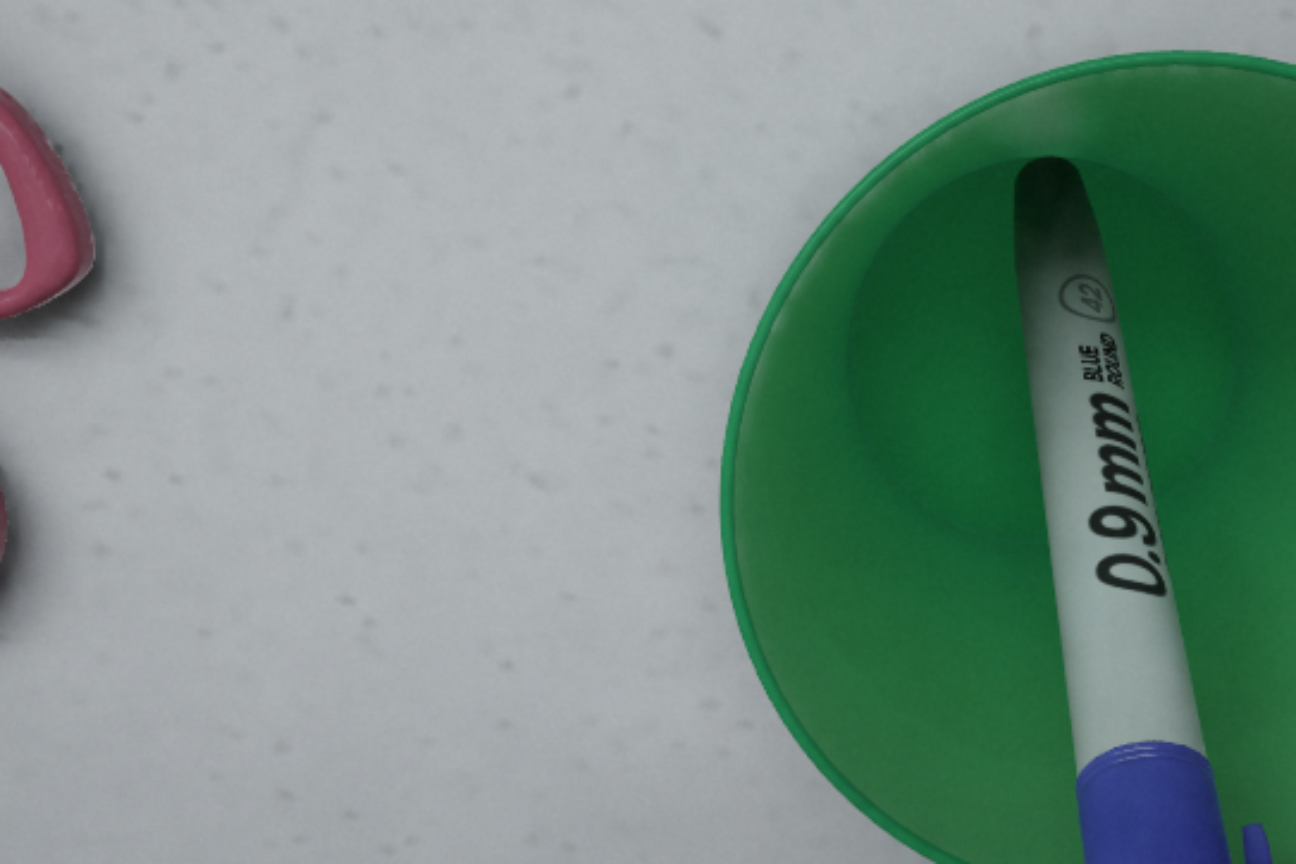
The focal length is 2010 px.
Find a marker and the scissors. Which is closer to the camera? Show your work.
Marker: pixel (1087, 435), depth ≈ 20.5 cm
Scissors: pixel (48, 254), depth ≈ 23.6 cm
Compare the depths: 20.5 < 23.6
Closer: marker
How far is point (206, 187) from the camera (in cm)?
24.4
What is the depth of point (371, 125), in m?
0.243
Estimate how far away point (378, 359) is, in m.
0.249
